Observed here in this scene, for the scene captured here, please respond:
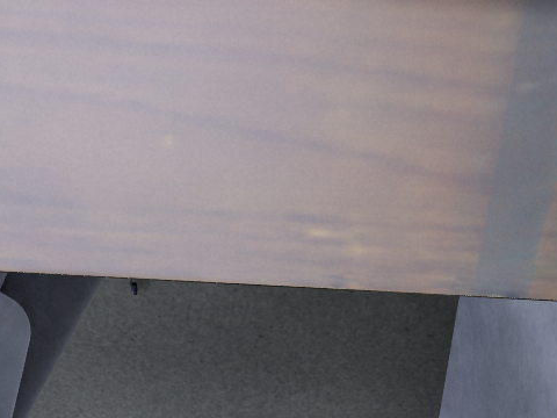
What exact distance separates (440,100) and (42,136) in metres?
0.121

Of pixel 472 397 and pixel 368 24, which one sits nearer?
pixel 368 24

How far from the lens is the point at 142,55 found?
179 millimetres

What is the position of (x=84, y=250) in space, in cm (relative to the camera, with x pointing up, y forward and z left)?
(-1.4, 21.6, 6.7)

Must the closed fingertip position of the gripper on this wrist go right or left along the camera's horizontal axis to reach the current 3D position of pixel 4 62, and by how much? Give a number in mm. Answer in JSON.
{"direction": "left", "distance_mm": 84}

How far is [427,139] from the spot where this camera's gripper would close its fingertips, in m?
0.119

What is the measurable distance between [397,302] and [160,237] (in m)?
1.146

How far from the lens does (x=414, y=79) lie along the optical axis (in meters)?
0.174

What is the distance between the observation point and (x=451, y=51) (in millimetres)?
169

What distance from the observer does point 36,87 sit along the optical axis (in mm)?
187

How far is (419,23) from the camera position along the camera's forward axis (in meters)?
0.166

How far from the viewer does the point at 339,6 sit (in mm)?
166

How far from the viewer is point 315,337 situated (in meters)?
1.373

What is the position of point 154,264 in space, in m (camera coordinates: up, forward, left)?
(-0.019, 0.216, 0.043)

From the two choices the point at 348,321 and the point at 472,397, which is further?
the point at 348,321

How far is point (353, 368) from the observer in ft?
4.626

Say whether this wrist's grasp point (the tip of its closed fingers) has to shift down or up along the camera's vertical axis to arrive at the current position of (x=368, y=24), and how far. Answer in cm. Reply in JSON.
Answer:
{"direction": "up", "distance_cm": 5.0}

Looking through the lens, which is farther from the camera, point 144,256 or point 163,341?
point 163,341

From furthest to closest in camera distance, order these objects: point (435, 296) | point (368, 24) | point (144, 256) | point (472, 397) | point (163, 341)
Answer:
1. point (163, 341)
2. point (435, 296)
3. point (472, 397)
4. point (144, 256)
5. point (368, 24)

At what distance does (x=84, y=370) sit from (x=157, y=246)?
1398mm

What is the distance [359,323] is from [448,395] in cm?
26.5

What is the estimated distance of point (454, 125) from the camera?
18.0 centimetres

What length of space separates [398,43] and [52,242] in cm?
13.2

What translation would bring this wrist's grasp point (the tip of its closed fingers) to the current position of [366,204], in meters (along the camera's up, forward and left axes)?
(0.001, 0.123, -0.023)

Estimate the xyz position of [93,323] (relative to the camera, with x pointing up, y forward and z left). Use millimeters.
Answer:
(-257, 1413, 415)

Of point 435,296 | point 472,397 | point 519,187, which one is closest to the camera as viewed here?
point 519,187

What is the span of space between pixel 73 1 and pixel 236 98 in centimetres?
5.1
